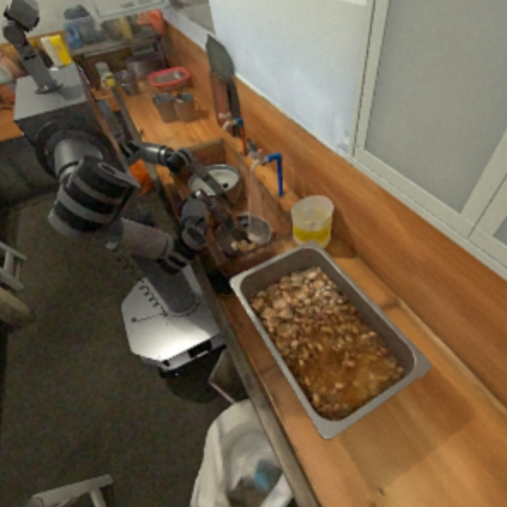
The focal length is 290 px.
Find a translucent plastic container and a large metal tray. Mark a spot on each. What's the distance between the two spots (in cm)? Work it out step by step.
Translucent plastic container: pixel (307, 223), depth ≈ 104.3 cm
Large metal tray: pixel (312, 254), depth ≈ 99.8 cm
Gap in the image plane ≈ 11.5 cm
Depth gap = 104.3 - 99.8 = 4.5 cm
Distance = sqrt(gap in the image plane^2 + depth gap^2) = sqrt(11.5^2 + 4.5^2) = 12.3 cm
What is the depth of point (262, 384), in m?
0.860
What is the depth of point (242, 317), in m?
1.002
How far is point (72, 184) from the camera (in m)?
0.572
